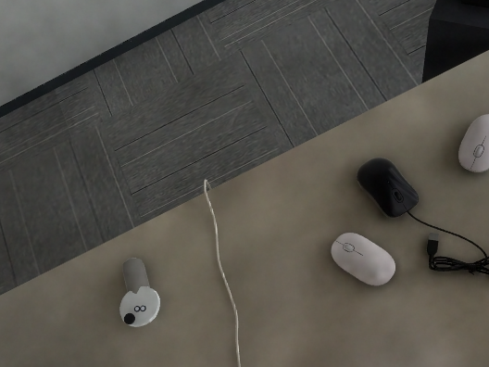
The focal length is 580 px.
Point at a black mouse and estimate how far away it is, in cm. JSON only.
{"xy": [382, 190], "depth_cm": 86.0}
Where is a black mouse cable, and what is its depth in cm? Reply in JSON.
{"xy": [472, 268], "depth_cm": 80.4}
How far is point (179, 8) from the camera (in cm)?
204.4
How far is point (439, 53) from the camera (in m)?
1.05
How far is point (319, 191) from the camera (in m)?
0.92
